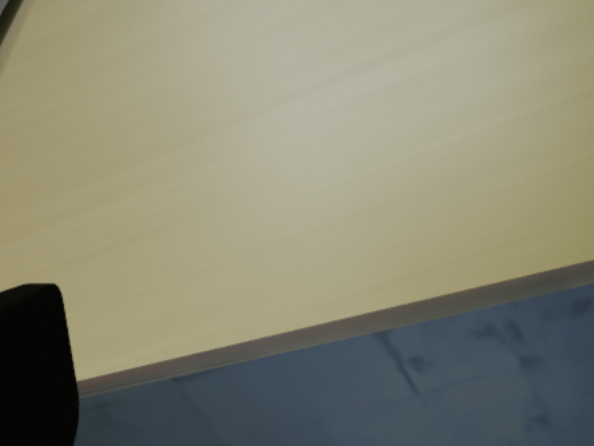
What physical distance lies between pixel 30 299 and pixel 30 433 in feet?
0.033

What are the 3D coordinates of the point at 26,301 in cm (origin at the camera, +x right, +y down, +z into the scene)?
(-2.0, 0.6, 6.4)

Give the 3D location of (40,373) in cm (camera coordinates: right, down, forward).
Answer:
(-2.0, 1.2, 6.7)

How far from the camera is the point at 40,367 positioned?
0.220 feet

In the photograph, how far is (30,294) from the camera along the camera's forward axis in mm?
65

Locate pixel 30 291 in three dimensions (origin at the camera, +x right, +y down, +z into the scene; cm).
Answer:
(-2.1, 0.5, 6.6)

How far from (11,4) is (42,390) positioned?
15.1 cm

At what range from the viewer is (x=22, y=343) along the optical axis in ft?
0.206

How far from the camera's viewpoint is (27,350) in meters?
0.064

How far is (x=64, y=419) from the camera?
7.3 cm

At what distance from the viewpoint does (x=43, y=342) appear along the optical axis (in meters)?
0.068

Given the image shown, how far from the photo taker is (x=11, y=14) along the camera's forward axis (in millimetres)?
194

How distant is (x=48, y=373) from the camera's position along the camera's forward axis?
6.9cm

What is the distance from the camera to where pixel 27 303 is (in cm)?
6.4
